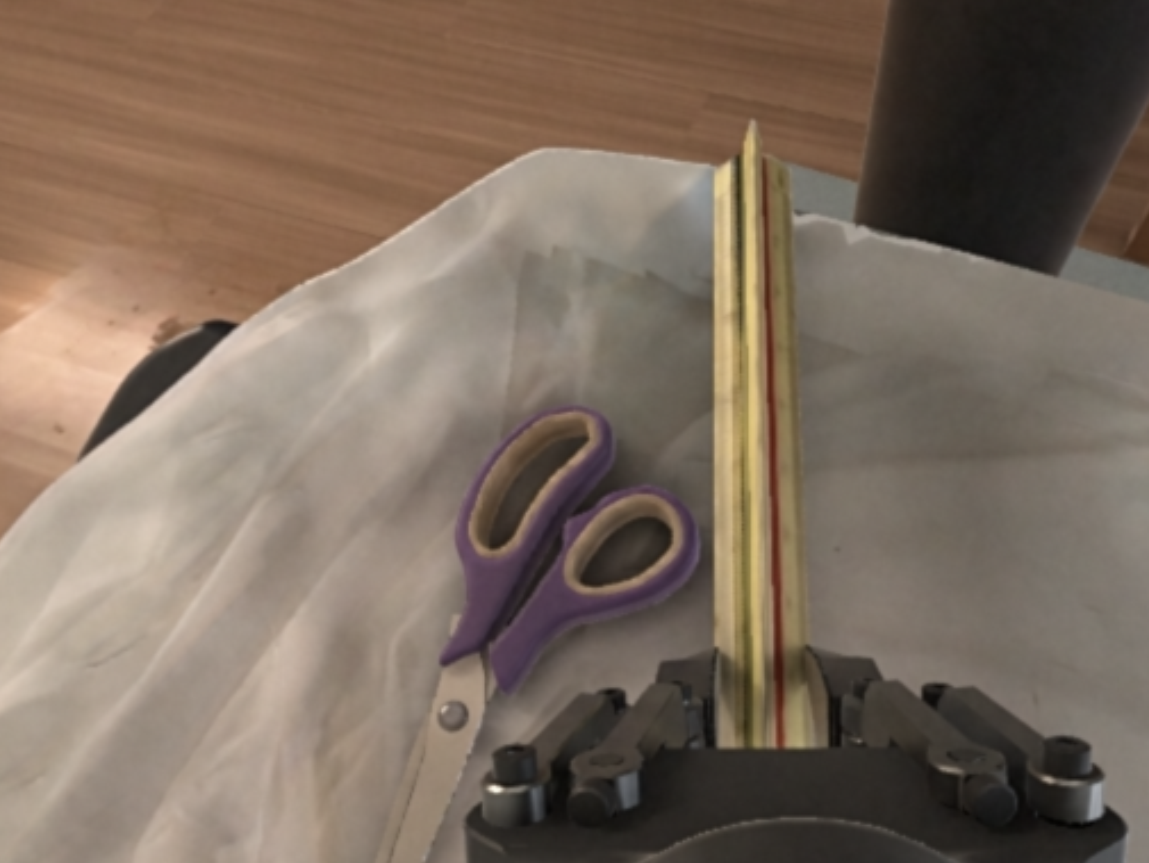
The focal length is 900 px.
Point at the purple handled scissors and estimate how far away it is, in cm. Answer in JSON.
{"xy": [447, 720], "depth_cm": 27.2}
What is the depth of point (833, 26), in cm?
136.5
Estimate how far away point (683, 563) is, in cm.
28.1
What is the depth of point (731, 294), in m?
0.28
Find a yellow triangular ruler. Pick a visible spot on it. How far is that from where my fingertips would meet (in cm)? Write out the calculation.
Where the fingertips would meet: pixel (762, 658), depth ≈ 24.3 cm
Yellow triangular ruler: pixel (772, 577), depth ≈ 24.3 cm
Forward = object depth − fingertip depth = 24.3 − 24.3 = 0.0 cm
Right of the fingertips ≈ 0.3 cm
Down from the fingertips ≈ -2.2 cm
Total distance = √(forward² + right² + down²) = √(0.0² + 0.3² + (-2.2)²) = 2.2 cm
